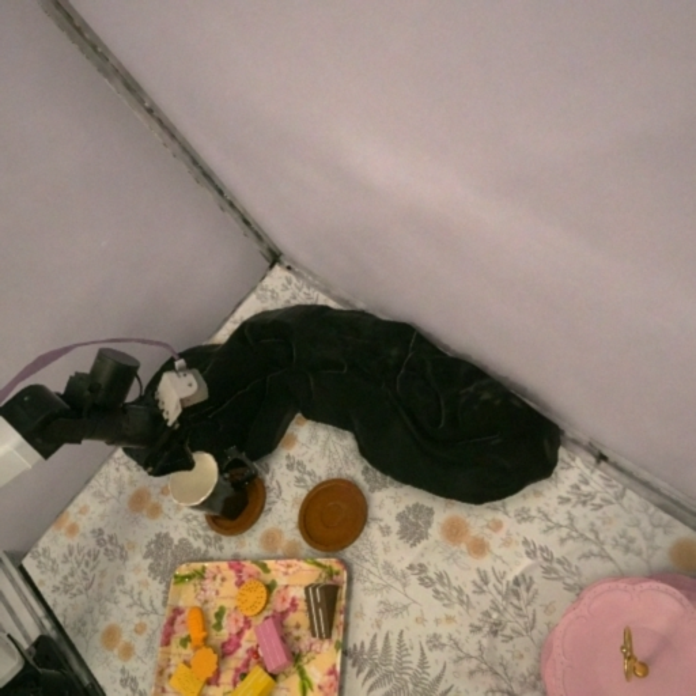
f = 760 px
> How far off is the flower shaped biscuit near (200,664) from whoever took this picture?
~1082 millimeters.
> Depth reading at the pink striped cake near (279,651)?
~1041 millimeters.
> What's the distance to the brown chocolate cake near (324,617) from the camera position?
~1046 millimeters.
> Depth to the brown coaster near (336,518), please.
~1129 millimeters.
